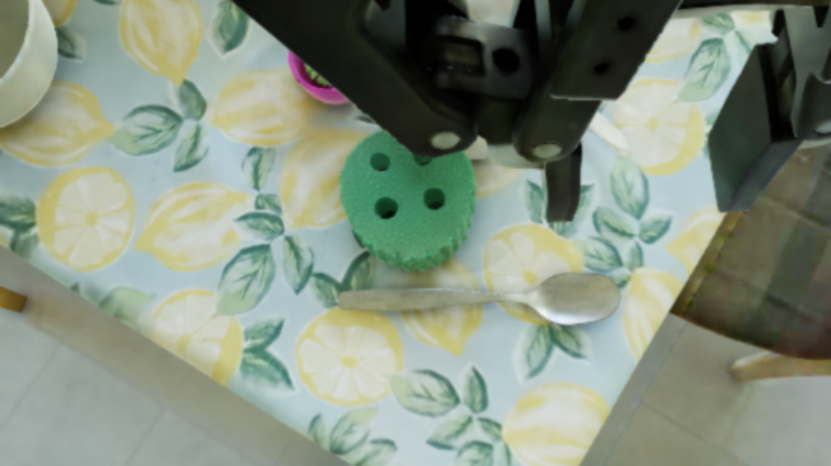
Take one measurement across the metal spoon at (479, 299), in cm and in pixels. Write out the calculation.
True size ~ 20.5 cm
Edge pixels: (339, 299), (619, 299)
Apparent size = 619 - 339 = 280 px
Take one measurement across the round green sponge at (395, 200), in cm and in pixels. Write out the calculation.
True size ~ 9.6 cm
Edge pixels: (340, 186), (472, 221)
Apparent size = sqrt((472 - 340)**2 + (221 - 186)**2) = 137 px
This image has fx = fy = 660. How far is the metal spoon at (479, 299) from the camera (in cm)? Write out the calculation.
Depth = focal length * true size / apparent size = 660 * 20.5 / 280 = 48.3 cm
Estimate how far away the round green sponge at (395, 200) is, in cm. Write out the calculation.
Depth = focal length * true size / apparent size = 660 * 9.6 / 137 = 46.2 cm
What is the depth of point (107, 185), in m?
0.496
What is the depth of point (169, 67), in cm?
50.9
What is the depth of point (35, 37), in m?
0.448
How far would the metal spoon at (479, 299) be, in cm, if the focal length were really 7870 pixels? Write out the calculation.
Depth = focal length * true size / apparent size = 7870 * 20.5 / 280 = 576.2 cm
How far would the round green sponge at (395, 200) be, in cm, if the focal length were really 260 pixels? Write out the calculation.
Depth = focal length * true size / apparent size = 260 * 9.6 / 137 = 18.2 cm
